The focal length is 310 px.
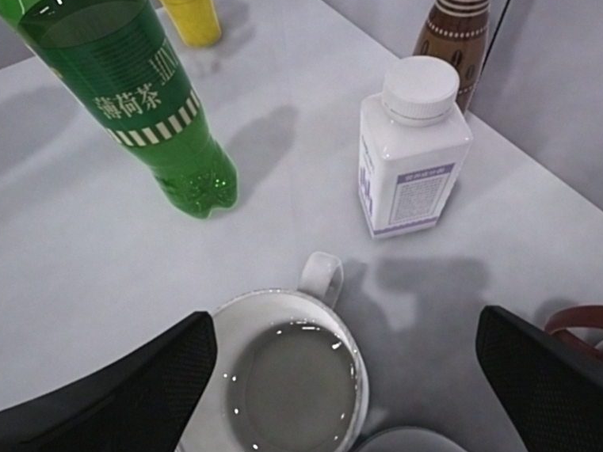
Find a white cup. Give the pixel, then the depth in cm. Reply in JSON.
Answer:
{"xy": [276, 363], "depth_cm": 19.5}

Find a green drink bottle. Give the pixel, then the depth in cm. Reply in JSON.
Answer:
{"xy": [93, 21], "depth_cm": 14.9}

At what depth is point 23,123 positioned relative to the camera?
39.5 centimetres

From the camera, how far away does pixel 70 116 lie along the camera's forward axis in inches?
15.39

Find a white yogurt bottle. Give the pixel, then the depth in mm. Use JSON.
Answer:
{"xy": [409, 137], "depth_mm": 169}

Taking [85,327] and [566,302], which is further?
[85,327]

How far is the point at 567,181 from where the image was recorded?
25.5cm

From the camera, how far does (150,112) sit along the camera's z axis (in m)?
0.188

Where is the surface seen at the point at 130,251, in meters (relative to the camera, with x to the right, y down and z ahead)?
(-0.143, 0.023, 0.285)

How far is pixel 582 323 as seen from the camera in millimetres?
147

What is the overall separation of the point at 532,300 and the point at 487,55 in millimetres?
221

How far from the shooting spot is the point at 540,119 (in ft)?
0.837

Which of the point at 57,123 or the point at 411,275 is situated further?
the point at 57,123

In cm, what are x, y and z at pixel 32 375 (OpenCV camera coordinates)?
(-19.0, 10.9, 24.3)

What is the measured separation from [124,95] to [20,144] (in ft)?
0.949

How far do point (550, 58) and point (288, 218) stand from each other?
0.241m

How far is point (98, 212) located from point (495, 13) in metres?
0.388

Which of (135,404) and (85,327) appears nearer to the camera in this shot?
(135,404)

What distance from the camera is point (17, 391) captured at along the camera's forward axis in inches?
9.41

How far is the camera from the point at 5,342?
260 mm
